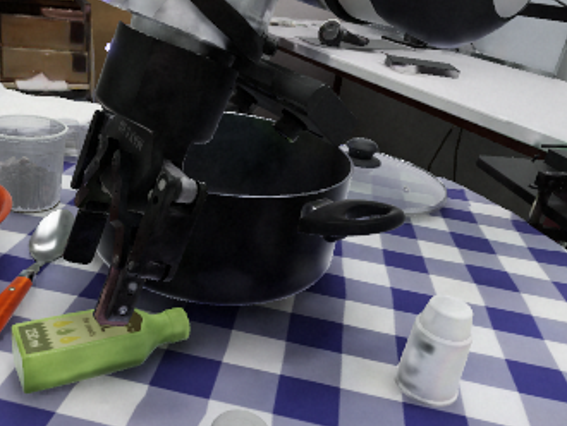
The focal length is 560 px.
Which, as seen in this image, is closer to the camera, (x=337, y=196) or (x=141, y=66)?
(x=141, y=66)

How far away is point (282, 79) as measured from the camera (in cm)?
34.3

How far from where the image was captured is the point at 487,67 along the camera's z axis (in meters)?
2.074

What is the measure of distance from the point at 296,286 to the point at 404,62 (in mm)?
1395

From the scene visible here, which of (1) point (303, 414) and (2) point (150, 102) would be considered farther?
(1) point (303, 414)

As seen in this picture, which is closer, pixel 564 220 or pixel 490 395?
pixel 490 395

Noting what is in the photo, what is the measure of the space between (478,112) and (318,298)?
3.294ft

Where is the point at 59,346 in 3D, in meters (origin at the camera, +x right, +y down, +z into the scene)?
(-0.144, 0.085, 0.347)

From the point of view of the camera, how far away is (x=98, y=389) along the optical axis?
0.361 meters

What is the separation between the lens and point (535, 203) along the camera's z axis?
82.4cm

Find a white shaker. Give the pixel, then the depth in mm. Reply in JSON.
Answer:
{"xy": [425, 363], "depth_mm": 400}

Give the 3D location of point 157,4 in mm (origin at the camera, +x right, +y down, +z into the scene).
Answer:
(-64, -105, 278)

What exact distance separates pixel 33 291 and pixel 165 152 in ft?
0.724

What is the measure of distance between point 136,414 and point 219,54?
226 mm

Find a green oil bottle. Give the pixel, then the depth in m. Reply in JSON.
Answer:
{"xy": [50, 365], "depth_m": 0.341}

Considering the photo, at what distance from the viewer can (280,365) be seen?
0.418 m

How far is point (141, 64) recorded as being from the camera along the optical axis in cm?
29.1

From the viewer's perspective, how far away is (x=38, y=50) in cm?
197.8

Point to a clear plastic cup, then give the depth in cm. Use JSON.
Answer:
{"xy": [26, 169], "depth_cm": 53.7}

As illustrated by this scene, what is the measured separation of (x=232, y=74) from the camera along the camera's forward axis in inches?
12.55
